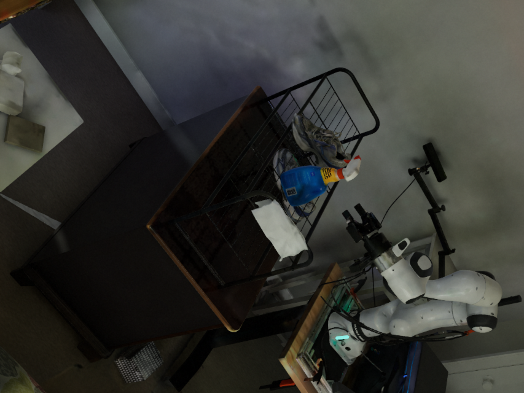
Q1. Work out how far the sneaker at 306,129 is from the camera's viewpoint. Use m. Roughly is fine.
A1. Approximately 2.4 m.

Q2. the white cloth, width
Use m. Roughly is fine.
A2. Approximately 0.1 m.

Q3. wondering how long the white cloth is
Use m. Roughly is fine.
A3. Approximately 0.2 m.

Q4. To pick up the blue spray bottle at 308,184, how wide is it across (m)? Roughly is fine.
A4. Approximately 0.1 m.

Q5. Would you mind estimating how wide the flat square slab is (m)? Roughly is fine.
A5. Approximately 0.1 m.

